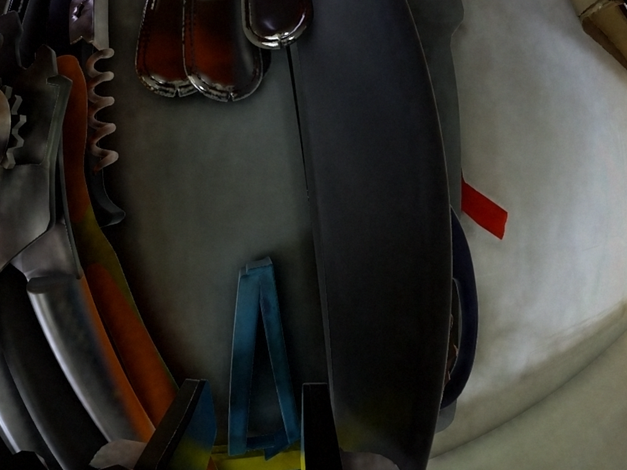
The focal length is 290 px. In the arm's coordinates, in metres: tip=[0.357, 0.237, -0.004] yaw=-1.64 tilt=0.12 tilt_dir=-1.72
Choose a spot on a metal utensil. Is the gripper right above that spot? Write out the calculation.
Metal utensil: pixel (216, 35)
Spot straight below the gripper: (256, 377)
Error right in the picture ≈ -0.011 m
Error up in the picture ≈ 0.111 m
Picture right, in the arm's axes = (cos(yaw), sin(yaw)) = (cos(-1.64), sin(-1.64)) = (-0.069, -0.998)
Picture up, in the arm's axes = (-sin(yaw), cos(yaw)) = (0.998, -0.069)
Move = error right × picture right + error up × picture up = -0.011 × (-0.069, -0.998) + 0.111 × (0.998, -0.069) = (0.112, 0.003) m
Target = tip + move = (0.357, 0.237) + (0.112, 0.003) = (0.469, 0.240) m
Distance to move = √(0.112² + 0.003²) = 0.112 m
Lined up (within 0.02 m)? 0.112 ≥ 0.02, so no
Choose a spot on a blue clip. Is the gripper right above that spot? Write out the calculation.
Blue clip: pixel (257, 281)
Spot straight below the gripper: (256, 377)
Error right in the picture ≈ 0.002 m
Error up in the picture ≈ 0.037 m
Picture right, in the arm's axes = (cos(yaw), sin(yaw)) = (cos(-1.64), sin(-1.64)) = (-0.069, -0.998)
Picture up, in the arm's axes = (-sin(yaw), cos(yaw)) = (0.998, -0.069)
Move = error right × picture right + error up × picture up = 0.002 × (-0.069, -0.998) + 0.037 × (0.998, -0.069) = (0.037, -0.005) m
Target = tip + move = (0.357, 0.237) + (0.037, -0.005) = (0.394, 0.232) m
Distance to move = √(0.037² + (-0.005)²) = 0.037 m
Lined up (within 0.02 m)? 0.037 ≥ 0.02, so no
